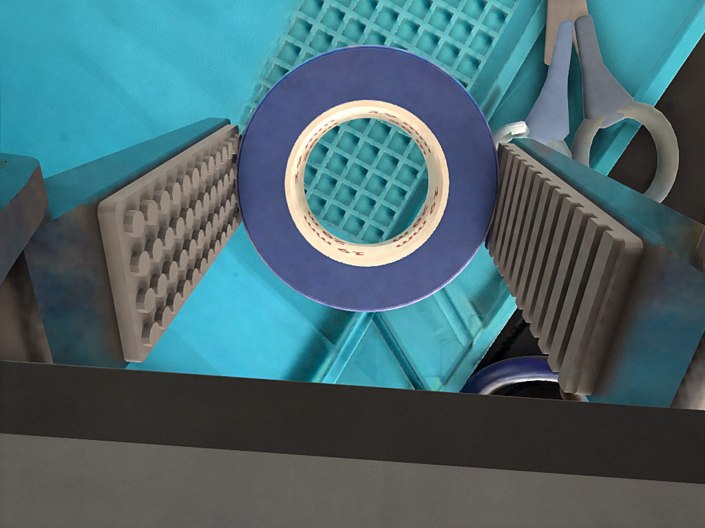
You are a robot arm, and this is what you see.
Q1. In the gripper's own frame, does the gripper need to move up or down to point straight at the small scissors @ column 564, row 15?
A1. Go up.

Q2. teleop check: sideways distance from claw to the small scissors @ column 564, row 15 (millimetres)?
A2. 60 mm to the right.

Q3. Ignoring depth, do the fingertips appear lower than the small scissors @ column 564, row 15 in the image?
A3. Yes.

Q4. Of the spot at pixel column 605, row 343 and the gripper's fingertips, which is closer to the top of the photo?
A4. The gripper's fingertips are nearer the top of the photo than the spot at pixel column 605, row 343.

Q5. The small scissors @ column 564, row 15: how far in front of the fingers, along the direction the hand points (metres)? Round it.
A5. 0.06 m from the fingertips.

